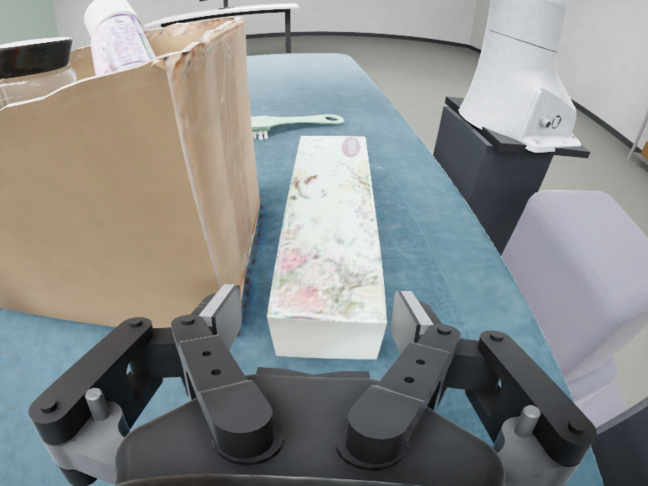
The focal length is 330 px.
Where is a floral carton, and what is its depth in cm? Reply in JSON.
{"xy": [327, 174], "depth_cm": 24.3}
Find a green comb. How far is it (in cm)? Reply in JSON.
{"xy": [269, 122], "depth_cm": 37.3}
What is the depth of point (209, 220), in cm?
13.4
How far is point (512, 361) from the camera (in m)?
0.085
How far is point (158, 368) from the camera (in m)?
0.099
